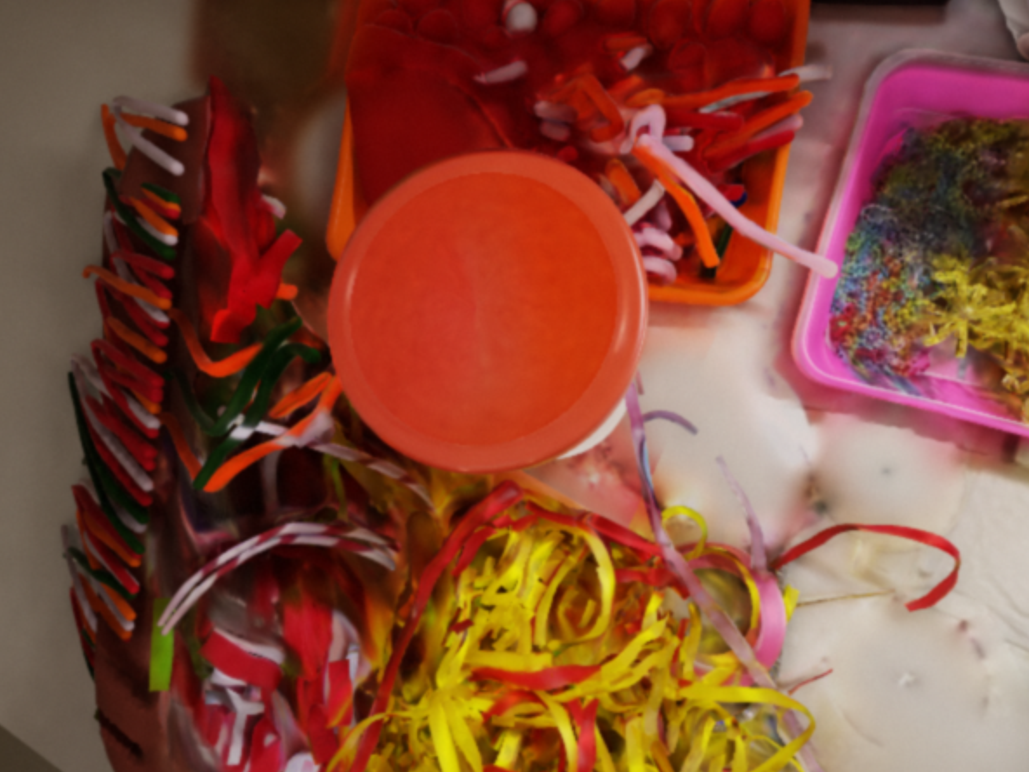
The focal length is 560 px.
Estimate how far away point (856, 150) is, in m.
0.285
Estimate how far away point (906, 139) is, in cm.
29.7
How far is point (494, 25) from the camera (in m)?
0.337
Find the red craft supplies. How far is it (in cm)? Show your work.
Position in the image: (557, 53)
Endpoints: (346, 85), (780, 147)
Size in pixels = sqrt((780 - 346)^2 + (147 - 85)^2) = 438 px
Actual size ≈ 25.1 cm
Depth = focal length * actual size / size in pixels = 560 * 25.1 / 438 = 32.1 cm
